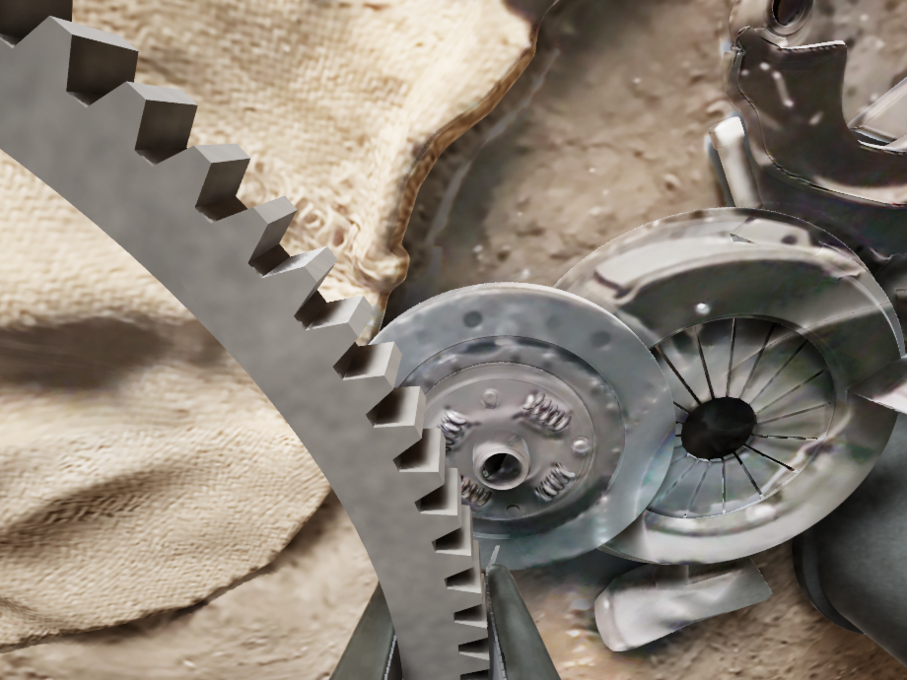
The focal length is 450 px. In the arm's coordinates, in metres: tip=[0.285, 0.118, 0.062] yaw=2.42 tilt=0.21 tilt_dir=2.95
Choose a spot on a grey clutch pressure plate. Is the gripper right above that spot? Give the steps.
Grey clutch pressure plate: pixel (854, 347)
Spot straight below the gripper: (398, 352)
Offset right in the image ≈ 0.231 m
Offset up in the image ≈ 0.004 m
Image right, in the arm's axes = (cos(yaw), sin(yaw)) = (cos(2.42), sin(2.42)) = (-0.751, 0.661)
Image up, in the arm's axes = (-sin(yaw), cos(yaw)) = (-0.661, -0.751)
Move = offset right × image right + offset up × image up = 0.231 × (-0.751, 0.661) + 0.004 × (-0.661, -0.751) = (-0.176, 0.150) m
Goal = tip + move = (0.285, 0.118) + (-0.176, 0.150) = (0.109, 0.268) m
Length of the move = √((-0.176)² + 0.150²) = 0.231 m
Lined up (within 0.02 m)? 0.231 ≥ 0.02, so no
